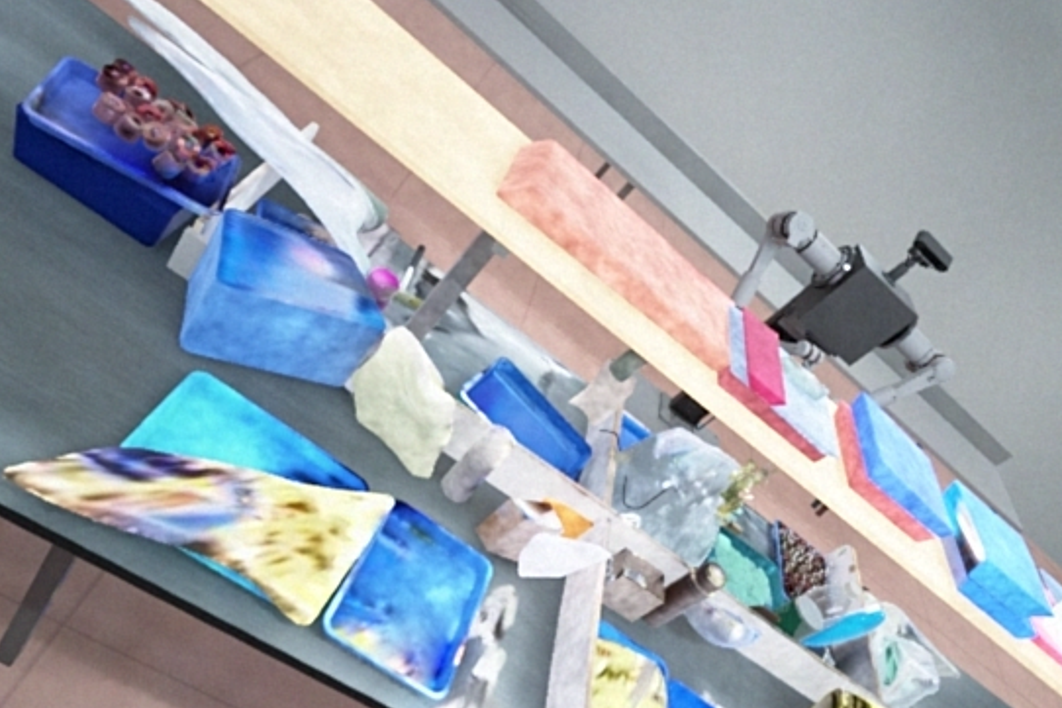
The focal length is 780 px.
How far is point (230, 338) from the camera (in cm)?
141.3
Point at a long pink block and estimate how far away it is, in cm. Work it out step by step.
Pixel: (580, 228)
Endpoints: (513, 159), (728, 333)
Apparent size = sqrt((728 - 513)**2 + (333 - 159)**2) = 277 px
True size ~ 48.5 cm
Depth = focal length * true size / apparent size = 780 * 48.5 / 277 = 136.6 cm
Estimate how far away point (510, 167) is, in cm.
130.6
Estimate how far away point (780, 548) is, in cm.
242.4
